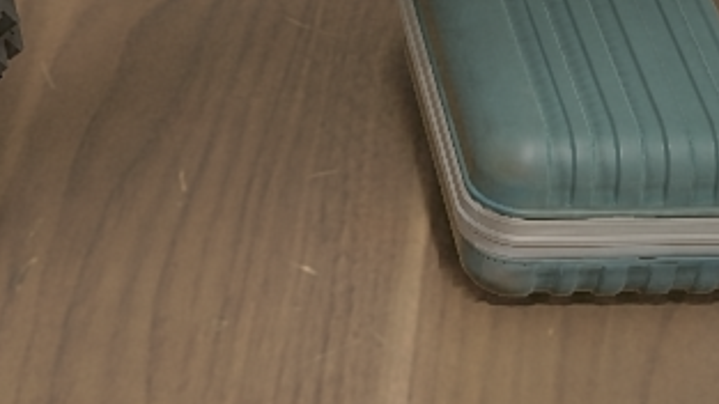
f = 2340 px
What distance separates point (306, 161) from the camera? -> 61.0 cm
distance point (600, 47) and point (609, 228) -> 5.1 cm
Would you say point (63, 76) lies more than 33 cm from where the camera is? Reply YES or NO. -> YES
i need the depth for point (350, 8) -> 67.3 cm
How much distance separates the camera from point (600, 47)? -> 57.5 cm
